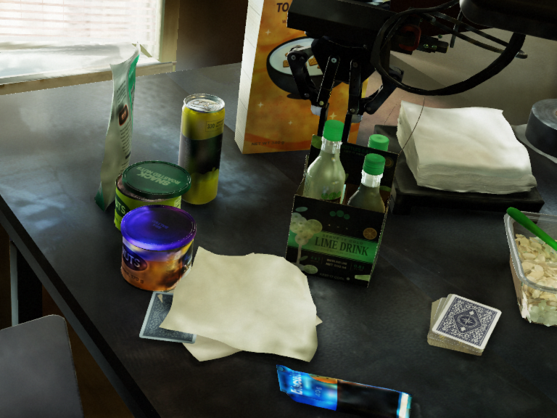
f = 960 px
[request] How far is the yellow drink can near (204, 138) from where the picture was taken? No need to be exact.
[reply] 1.26 metres
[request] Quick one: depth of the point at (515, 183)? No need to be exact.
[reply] 1.37 metres
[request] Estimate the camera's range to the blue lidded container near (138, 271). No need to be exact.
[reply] 1.13 metres
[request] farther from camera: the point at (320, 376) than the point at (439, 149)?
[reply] No
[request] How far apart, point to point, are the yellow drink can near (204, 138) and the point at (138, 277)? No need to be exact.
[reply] 0.23 metres
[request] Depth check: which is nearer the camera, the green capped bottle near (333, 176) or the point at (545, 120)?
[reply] The green capped bottle near (333, 176)
